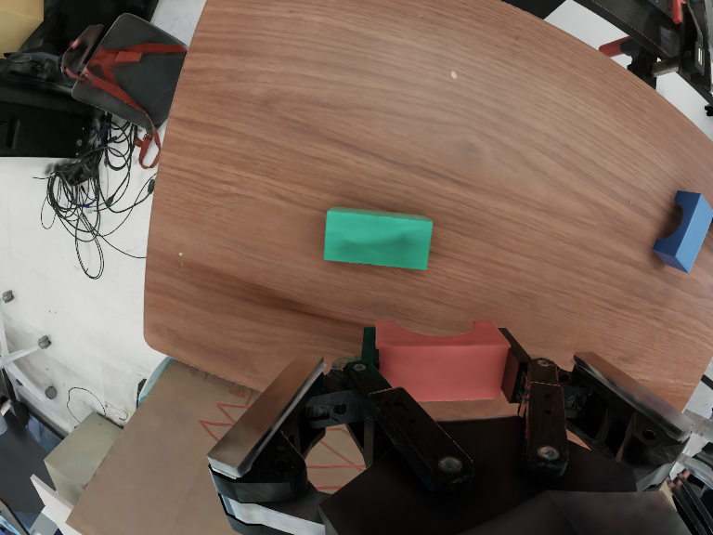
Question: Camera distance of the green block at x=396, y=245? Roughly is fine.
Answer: Depth: 7 in.

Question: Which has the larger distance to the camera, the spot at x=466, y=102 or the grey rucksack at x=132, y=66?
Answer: The grey rucksack at x=132, y=66 is deeper.

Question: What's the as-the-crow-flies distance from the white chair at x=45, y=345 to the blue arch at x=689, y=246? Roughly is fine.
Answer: It's about 81 in.

